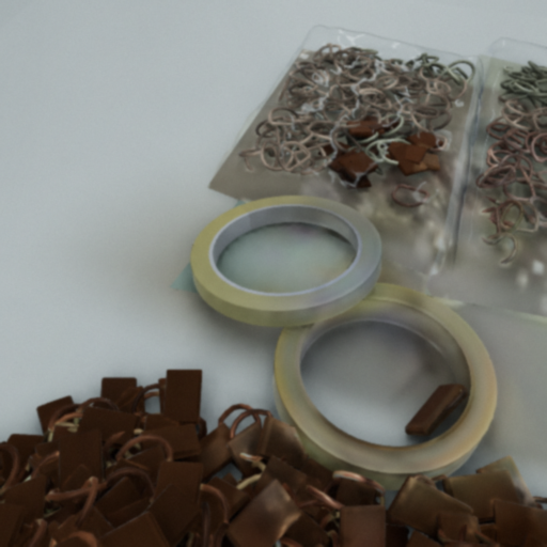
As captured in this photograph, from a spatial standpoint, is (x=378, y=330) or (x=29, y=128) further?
(x=29, y=128)

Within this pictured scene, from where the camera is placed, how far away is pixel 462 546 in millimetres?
200

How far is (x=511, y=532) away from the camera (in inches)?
8.70

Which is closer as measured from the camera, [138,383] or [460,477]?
[460,477]

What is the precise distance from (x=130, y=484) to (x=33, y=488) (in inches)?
1.36

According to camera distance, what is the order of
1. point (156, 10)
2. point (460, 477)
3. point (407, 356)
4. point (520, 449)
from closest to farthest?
point (460, 477) → point (520, 449) → point (407, 356) → point (156, 10)

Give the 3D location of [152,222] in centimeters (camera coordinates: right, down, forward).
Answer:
(-7.2, -3.0, 34.7)

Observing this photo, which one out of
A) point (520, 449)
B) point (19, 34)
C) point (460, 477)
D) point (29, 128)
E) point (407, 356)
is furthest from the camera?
point (19, 34)

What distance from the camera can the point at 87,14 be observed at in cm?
51.9

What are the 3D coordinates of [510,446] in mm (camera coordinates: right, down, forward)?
(105, 76, 259)

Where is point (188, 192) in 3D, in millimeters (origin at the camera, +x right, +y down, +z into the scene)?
(-53, -50, 365)

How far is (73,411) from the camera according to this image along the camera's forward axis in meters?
0.26

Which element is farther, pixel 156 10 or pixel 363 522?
pixel 156 10

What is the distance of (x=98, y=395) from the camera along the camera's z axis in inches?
10.64

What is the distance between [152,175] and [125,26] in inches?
8.12

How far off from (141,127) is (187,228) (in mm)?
107

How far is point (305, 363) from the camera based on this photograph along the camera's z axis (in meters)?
0.28

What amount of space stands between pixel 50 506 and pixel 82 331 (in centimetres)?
10.2

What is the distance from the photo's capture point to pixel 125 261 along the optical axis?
0.33 metres

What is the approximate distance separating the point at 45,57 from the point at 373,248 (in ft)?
1.08

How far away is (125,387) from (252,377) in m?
0.06

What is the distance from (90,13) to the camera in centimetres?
52.1

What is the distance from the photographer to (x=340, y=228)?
0.33 m
